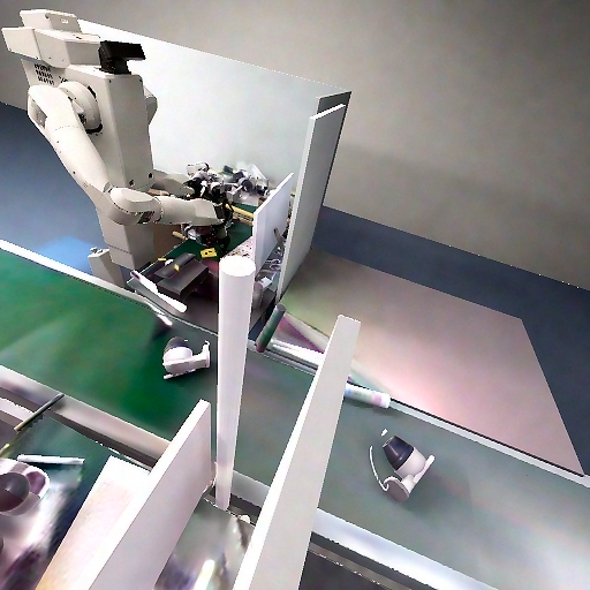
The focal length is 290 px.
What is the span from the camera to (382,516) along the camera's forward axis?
0.82 m

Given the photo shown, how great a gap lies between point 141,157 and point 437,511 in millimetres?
1703

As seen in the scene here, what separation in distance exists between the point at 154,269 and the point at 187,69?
1677 mm

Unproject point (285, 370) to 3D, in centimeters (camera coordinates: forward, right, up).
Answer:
(112.0, -3.7, -28.8)

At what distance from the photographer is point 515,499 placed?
919 millimetres

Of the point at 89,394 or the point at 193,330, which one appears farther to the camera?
the point at 193,330

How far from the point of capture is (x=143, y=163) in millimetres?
1314

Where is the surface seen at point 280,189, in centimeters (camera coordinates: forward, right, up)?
(139.0, -6.8, 49.9)

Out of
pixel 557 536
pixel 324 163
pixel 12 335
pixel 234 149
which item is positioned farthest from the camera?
pixel 234 149

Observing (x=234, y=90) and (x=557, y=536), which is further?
(x=234, y=90)

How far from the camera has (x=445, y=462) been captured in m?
0.97

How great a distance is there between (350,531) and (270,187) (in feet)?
7.23

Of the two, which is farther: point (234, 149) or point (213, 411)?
point (234, 149)

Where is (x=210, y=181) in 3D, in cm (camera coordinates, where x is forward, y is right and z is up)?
(205.4, -59.2, 79.4)

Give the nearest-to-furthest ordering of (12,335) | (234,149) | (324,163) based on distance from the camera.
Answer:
(12,335), (324,163), (234,149)

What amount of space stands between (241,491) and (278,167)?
7.047ft

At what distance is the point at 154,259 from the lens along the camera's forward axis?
264.6cm

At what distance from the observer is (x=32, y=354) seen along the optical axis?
0.99 meters

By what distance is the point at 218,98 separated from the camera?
2.16 meters

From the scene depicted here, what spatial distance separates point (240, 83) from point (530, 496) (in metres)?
2.65

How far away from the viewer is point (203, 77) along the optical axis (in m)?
2.11

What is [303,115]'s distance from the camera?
203.3 centimetres

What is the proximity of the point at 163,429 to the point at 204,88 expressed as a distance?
7.596ft
